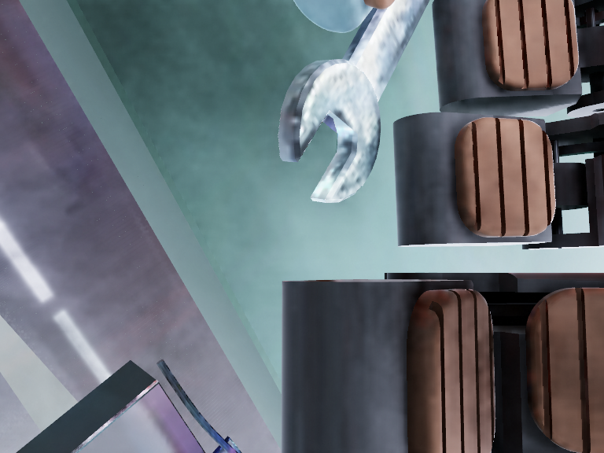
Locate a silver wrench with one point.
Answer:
(310, 93)

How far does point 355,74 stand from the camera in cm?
8.4

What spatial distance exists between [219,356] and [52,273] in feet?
1.172

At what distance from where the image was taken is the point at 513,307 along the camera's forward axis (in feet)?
0.226

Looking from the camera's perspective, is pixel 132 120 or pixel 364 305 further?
pixel 132 120

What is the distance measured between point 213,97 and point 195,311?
958 mm

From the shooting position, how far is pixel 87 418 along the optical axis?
0.635ft

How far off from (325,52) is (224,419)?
1.078 m

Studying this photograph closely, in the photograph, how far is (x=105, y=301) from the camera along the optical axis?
3.013 ft

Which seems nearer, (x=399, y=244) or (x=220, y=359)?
(x=399, y=244)

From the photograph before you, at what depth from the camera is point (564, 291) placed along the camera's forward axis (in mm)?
61

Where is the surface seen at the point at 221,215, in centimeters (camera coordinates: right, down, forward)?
(-1.6, -0.2, 10.9)

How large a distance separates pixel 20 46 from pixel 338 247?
819 mm

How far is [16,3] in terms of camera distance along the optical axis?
782mm

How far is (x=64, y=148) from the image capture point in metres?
0.847

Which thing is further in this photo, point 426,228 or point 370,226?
point 370,226

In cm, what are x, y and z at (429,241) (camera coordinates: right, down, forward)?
(1.9, 0.2, 8.1)

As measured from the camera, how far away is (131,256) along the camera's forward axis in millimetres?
937

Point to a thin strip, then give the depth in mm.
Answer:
(167, 375), 202 mm
